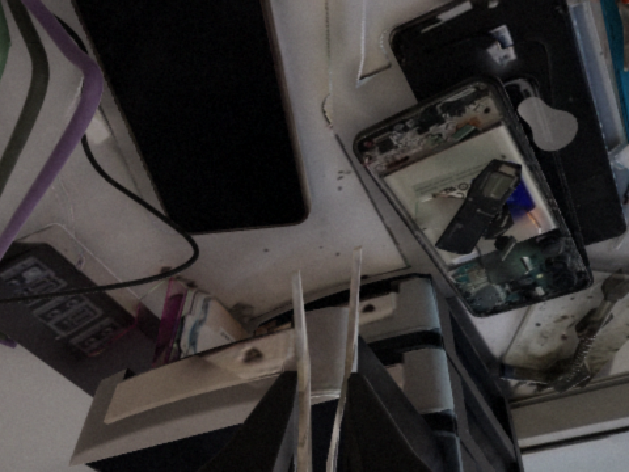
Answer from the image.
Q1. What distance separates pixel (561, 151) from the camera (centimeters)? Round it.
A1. About 29 centimeters.

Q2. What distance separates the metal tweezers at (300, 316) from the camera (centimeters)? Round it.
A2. About 9 centimeters.

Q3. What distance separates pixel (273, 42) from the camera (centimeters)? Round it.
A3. About 25 centimeters.

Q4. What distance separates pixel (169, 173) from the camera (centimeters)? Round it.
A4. About 30 centimeters.

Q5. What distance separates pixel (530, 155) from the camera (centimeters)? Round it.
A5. About 28 centimeters.

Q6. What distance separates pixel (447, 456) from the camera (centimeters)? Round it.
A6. About 28 centimeters.

